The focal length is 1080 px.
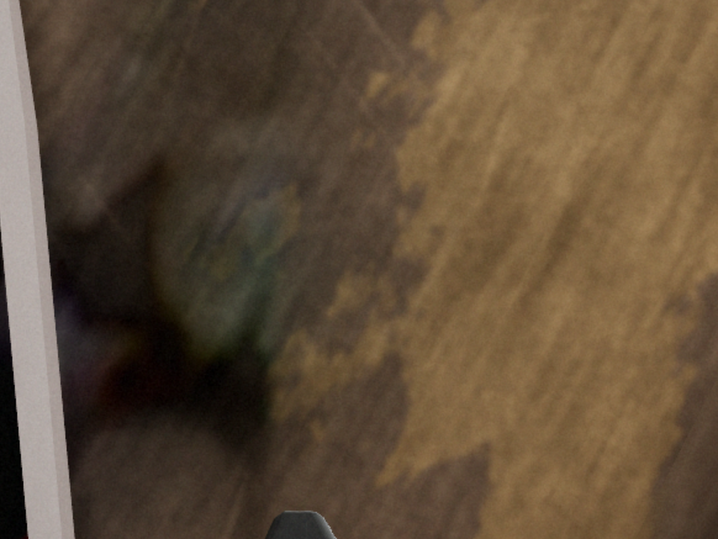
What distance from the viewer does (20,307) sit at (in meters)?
0.153

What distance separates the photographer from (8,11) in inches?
6.15

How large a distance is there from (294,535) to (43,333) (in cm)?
6.8

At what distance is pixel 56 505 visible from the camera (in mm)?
155

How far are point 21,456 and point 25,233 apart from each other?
32mm

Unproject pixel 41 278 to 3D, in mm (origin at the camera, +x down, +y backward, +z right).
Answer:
(1, -157, -46)

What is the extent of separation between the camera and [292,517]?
107mm

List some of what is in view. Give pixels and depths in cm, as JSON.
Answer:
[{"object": "pointed metal bar", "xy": [8, 458], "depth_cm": 15.2}]

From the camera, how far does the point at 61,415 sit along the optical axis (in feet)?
0.523

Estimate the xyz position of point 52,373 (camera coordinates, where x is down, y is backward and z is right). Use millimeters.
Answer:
(15, -157, -45)

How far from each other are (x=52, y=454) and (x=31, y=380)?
0.036 ft

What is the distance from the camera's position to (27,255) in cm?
15.5

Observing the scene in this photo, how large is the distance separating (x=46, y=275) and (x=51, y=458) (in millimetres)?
26

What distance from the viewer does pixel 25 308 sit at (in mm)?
154

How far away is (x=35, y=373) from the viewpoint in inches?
6.07
